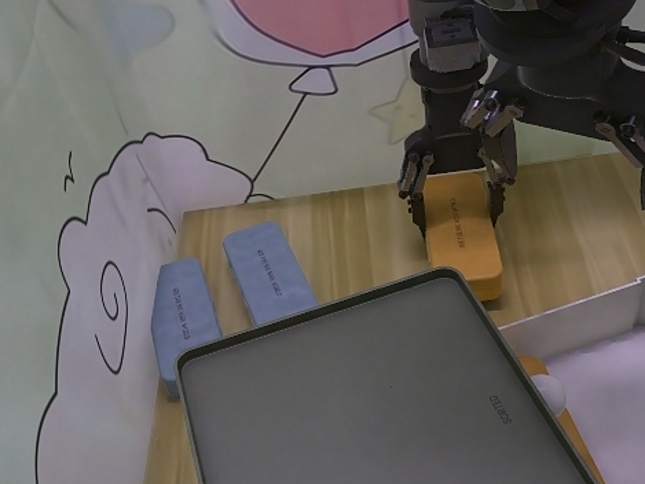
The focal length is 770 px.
(1) If I'm looking through this camera, how far away is the spot at pixel (x=345, y=391), in cm? Number only.
Solution: 47.1
(2) How much more remote from the camera is the blue glasses case at (x=263, y=246) than the spot at pixel (x=410, y=296), in cm? Number only.
Solution: 31.4
(3) Depth-wise, which is further back, the spot at pixel (x=454, y=356) or the spot at pixel (x=493, y=198)?
Solution: spot at pixel (x=493, y=198)
(4) Is the spot at pixel (x=592, y=256) nearer than 100 centimetres to the camera or not? Return a boolean.
Solution: true
(5) What's the 3D distance the spot at pixel (x=592, y=256) to the spot at pixel (x=493, y=198), in cm? Number only.
Solution: 12.2
(6) How far apart are the blue glasses case at (x=263, y=246) and the spot at pixel (x=399, y=403) in real space, point to point, in cm? Number only.
Solution: 40.3
